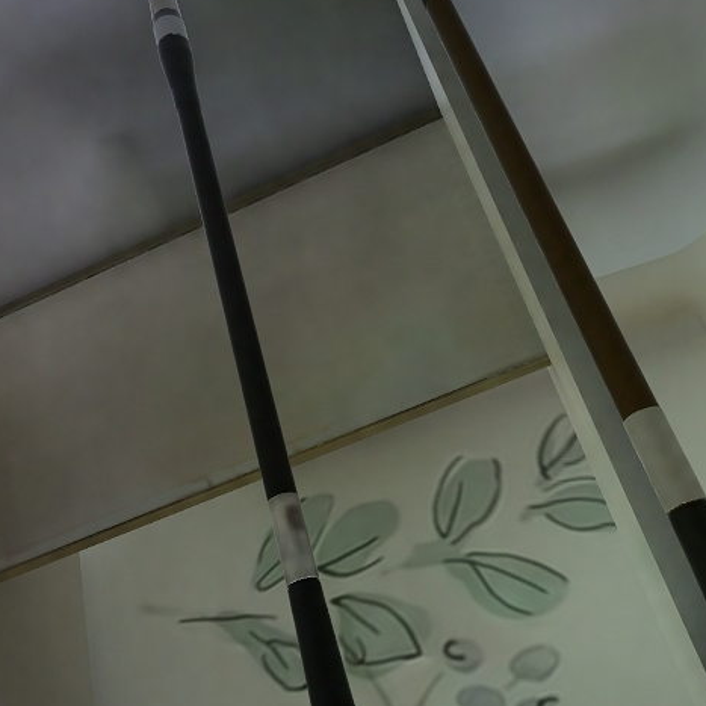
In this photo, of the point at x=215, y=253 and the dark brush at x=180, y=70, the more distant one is the dark brush at x=180, y=70.
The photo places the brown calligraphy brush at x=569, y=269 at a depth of 190 millimeters.
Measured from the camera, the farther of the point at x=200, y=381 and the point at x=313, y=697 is the point at x=200, y=381.
